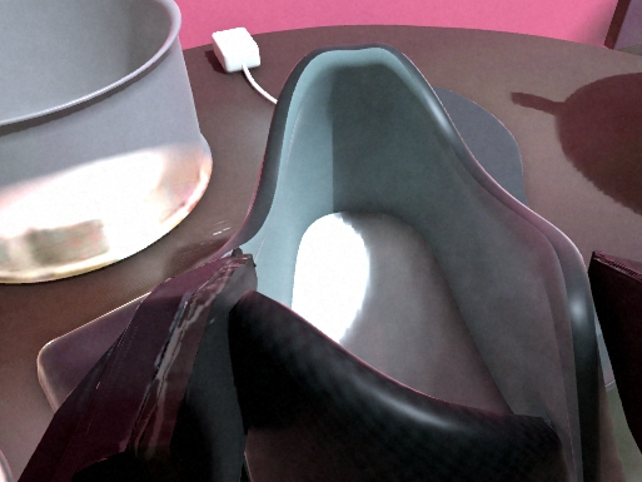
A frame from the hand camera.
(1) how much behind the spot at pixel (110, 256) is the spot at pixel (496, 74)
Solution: 5.1 inches
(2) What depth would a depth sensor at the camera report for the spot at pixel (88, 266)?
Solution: 11.7 inches
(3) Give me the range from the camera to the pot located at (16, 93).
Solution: 15.1 inches
